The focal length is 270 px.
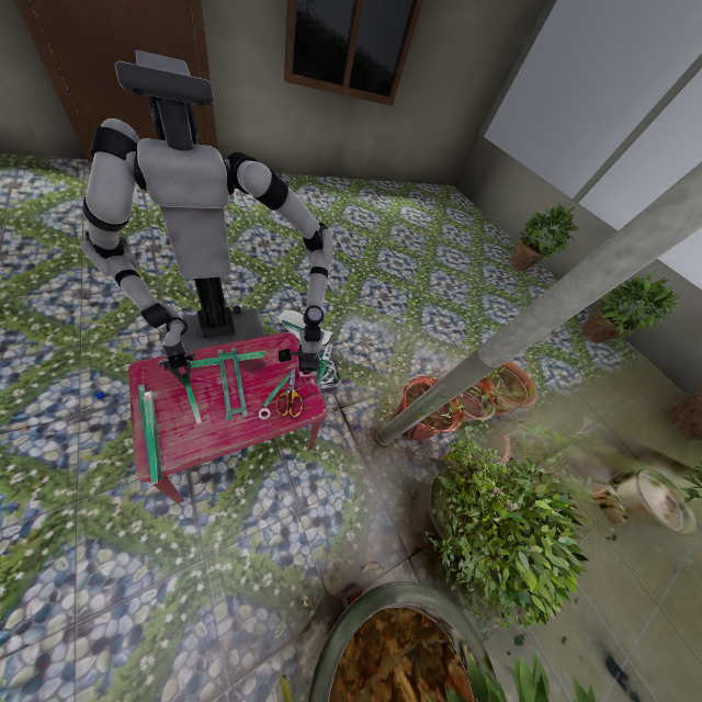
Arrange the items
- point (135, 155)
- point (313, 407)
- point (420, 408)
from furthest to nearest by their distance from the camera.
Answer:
point (420, 408) → point (313, 407) → point (135, 155)

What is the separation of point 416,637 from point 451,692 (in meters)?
0.405

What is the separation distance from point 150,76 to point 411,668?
169.5cm

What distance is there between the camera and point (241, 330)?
150.0 centimetres

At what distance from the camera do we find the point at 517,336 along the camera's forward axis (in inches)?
28.96

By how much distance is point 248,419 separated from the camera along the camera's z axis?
0.961 metres

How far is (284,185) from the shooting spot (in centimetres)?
76.9

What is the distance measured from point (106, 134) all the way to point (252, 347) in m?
0.719

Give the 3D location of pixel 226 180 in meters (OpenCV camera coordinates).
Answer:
(-0.347, -0.476, 0.756)

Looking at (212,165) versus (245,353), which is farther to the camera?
(245,353)

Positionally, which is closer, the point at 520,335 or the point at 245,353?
the point at 520,335

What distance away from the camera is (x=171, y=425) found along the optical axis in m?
0.888

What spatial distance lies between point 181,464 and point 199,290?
2.315 feet

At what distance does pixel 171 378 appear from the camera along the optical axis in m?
0.973

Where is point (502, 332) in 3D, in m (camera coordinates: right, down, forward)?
(0.435, -0.052, 0.775)

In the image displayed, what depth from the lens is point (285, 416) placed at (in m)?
1.002

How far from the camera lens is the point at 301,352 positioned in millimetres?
980

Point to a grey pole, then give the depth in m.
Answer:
[679,221], 0.460 m
